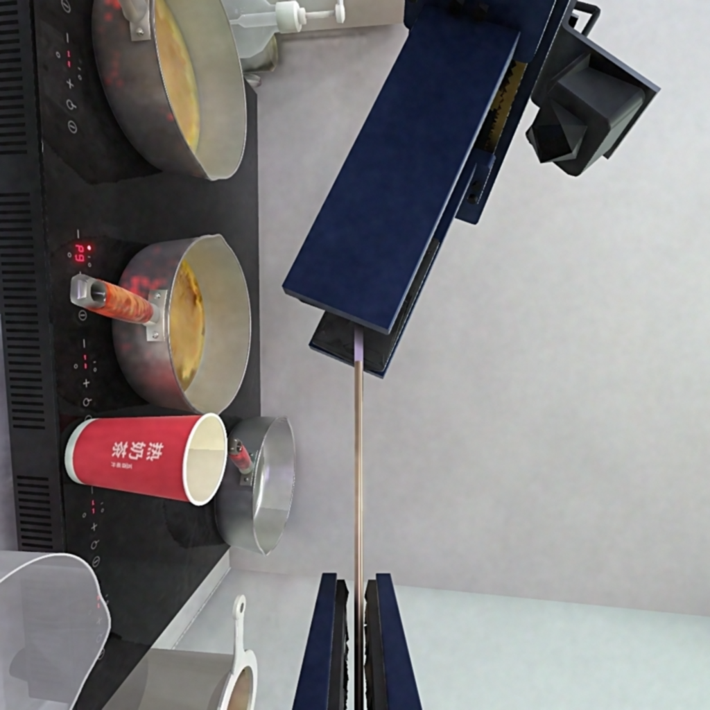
Query: lateral offset of the red paper cup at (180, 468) from the gripper fingers? (in metres) No need to be exact.
Result: left by 0.16 meters
Query: Give the along-axis distance from the fingertip plane to the red paper cup. (in metres) No need to be exact.
Result: 0.28 meters
